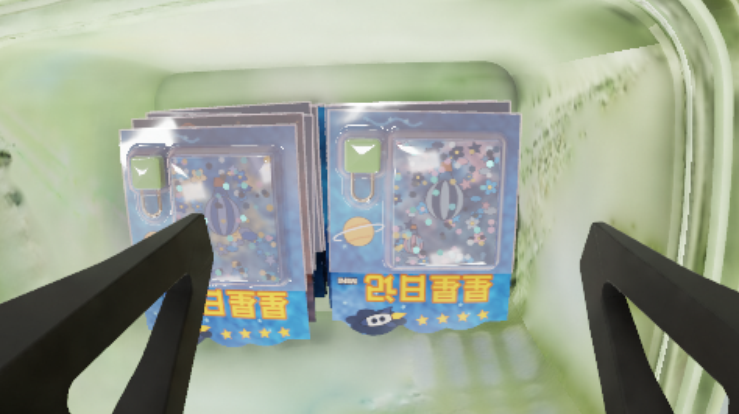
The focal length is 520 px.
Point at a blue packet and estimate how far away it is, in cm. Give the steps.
Location: (429, 248)
Opposite edges: (329, 222), (516, 222)
Size in the image = 516 − 329 = 187 px
Physical size ≈ 9.7 cm
Distance = focal length × physical size ÷ size in the image = 520 × 9.7 ÷ 187 = 27.0 cm
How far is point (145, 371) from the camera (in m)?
0.090
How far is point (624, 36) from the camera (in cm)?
16.9
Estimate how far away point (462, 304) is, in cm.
27.1
